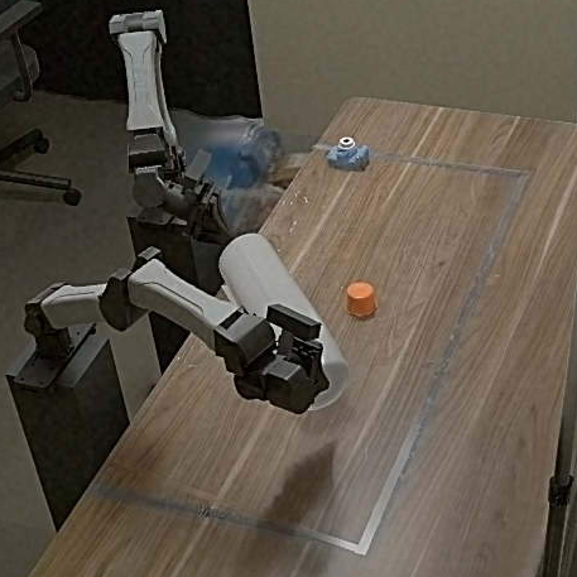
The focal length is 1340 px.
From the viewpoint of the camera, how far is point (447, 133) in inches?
114.26

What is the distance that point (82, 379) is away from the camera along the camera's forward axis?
240.3 centimetres

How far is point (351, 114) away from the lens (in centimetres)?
300.1

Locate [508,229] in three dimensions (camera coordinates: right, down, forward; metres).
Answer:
(0.428, -0.115, 2.612)

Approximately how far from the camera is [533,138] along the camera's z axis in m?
2.854

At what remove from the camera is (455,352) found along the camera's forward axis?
2.344m

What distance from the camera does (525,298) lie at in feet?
8.008

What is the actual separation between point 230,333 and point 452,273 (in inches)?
26.62

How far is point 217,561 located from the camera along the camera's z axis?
2023 millimetres

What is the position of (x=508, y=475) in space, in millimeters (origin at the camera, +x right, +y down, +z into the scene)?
(349, 296, 2102)

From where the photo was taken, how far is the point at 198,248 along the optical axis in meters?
2.797

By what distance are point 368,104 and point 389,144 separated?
17.7 cm

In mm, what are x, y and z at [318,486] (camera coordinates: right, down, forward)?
(48, 317, 2124)

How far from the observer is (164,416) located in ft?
7.515

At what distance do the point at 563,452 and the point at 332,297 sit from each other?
3.174 feet

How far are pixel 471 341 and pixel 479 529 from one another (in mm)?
440
